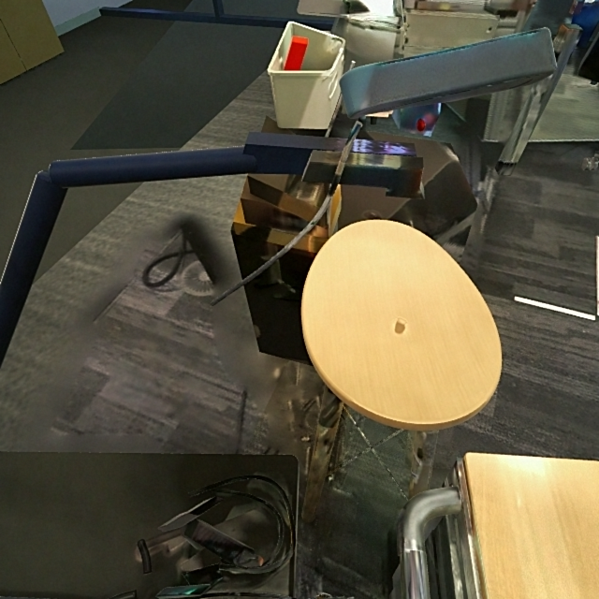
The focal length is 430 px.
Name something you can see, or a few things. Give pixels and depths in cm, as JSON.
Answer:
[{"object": "wooden stool", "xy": [383, 286], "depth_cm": 74.6}]

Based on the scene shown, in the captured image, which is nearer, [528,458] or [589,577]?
[589,577]

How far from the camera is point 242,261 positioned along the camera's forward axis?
1187 mm

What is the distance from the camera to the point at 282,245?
108.7 cm

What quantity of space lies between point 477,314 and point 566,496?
0.34 metres

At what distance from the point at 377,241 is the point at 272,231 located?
0.32 m

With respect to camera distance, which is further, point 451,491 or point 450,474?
point 450,474

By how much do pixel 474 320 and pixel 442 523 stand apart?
1.075 ft

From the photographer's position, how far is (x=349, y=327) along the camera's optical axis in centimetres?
69.7

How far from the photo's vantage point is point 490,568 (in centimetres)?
37.2

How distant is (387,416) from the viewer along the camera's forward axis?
22.18 inches

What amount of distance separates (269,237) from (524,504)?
79.1cm

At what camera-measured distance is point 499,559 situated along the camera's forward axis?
376 mm

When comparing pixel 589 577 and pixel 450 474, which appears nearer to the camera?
pixel 589 577

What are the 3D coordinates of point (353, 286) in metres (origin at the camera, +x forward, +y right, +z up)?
(0.750, 0.094, 0.022)

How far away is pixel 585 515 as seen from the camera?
0.39 meters

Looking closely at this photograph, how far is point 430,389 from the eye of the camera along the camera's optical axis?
1.953 ft

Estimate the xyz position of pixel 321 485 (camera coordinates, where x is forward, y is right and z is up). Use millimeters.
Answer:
(1031, 53, -447)
